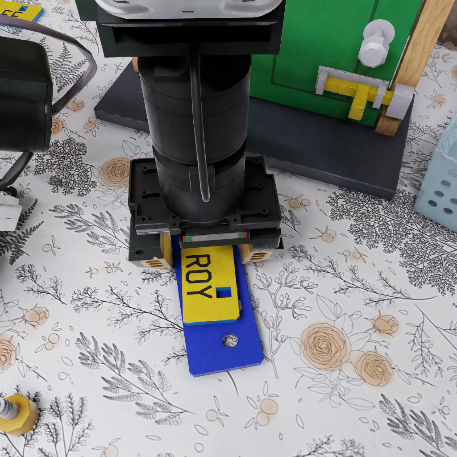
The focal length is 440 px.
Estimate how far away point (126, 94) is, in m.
0.491
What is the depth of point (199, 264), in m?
0.376
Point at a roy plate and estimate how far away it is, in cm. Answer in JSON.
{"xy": [205, 267], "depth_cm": 37.5}
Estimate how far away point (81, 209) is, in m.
0.424
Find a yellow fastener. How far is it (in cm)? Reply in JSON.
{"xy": [21, 418], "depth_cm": 30.5}
